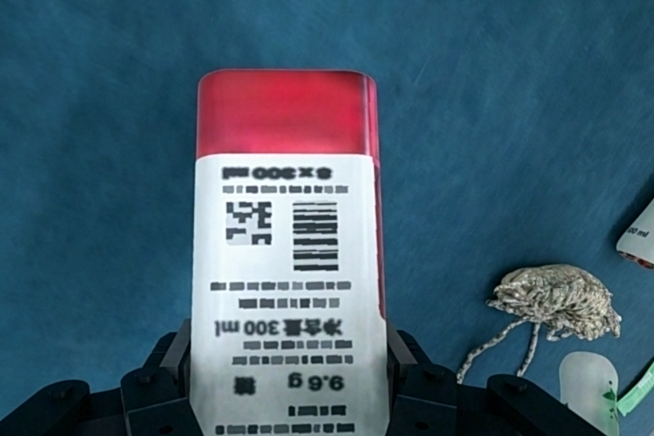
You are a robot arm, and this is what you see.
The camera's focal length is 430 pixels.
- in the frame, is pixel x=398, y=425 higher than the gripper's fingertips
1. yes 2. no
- 2
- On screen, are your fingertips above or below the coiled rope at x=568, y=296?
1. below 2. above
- 1
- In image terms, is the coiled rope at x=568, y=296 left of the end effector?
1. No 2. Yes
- 1
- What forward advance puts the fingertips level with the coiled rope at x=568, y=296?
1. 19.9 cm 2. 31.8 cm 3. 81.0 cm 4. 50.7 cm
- 1
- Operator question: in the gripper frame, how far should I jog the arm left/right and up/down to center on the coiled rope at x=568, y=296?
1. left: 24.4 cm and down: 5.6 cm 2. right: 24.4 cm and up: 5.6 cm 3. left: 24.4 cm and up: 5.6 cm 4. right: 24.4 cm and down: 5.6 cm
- 4
